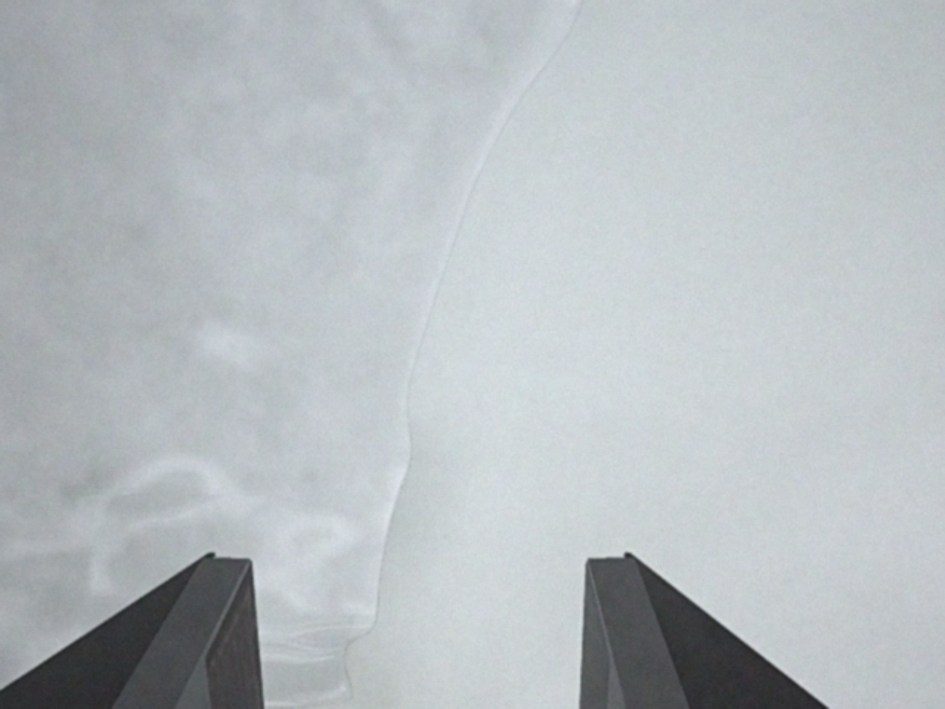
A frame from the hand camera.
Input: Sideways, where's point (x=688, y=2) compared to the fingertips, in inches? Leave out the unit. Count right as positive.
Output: 1.9
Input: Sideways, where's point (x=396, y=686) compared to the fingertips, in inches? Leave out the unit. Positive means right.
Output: -0.5
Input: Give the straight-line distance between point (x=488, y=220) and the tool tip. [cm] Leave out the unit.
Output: 8.6
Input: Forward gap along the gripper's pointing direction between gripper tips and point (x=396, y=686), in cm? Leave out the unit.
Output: 8.9
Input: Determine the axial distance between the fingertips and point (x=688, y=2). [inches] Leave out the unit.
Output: 3.1
